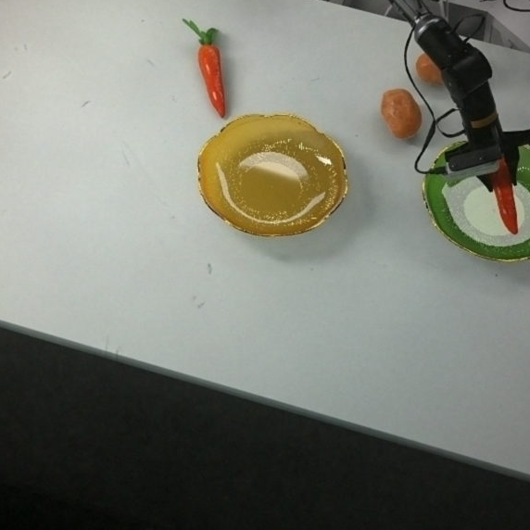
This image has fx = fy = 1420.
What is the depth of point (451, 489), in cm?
287.5
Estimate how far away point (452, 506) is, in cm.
285.5
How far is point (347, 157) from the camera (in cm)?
238.6
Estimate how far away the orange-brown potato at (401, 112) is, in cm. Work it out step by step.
True size ~ 8.8 cm
Edge pixels: (388, 90), (414, 134)
Size in pixels = sqrt((414 - 388)**2 + (134 - 90)**2) = 51 px
Depth = focal length * true size / size in pixels = 1420 * 8.8 / 51 = 245.0 cm
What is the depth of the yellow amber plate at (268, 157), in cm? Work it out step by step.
True size ~ 24.2 cm
Edge pixels: (198, 175), (346, 175)
Size in pixels = 346 - 198 = 148 px
Depth = focal length * true size / size in pixels = 1420 * 24.2 / 148 = 232.2 cm
